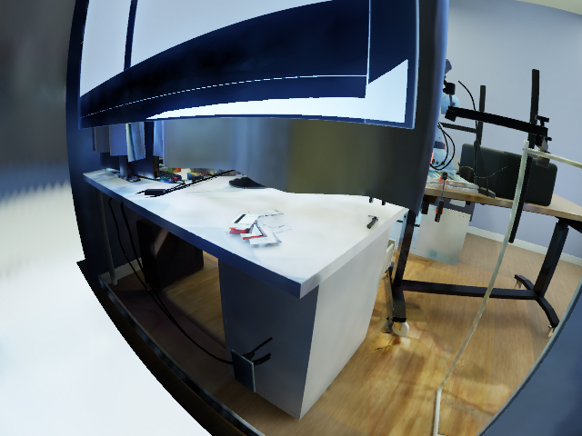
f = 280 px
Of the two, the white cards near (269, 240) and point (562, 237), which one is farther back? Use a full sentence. From the camera's viewpoint, the farther of the white cards near (269, 240) and point (562, 237) is point (562, 237).
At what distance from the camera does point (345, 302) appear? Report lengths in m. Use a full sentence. The camera's distance to point (345, 302) comes out to 0.833 m.
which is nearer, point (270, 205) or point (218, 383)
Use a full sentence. Of point (218, 383) and point (270, 205), the one nearer the lens is point (270, 205).
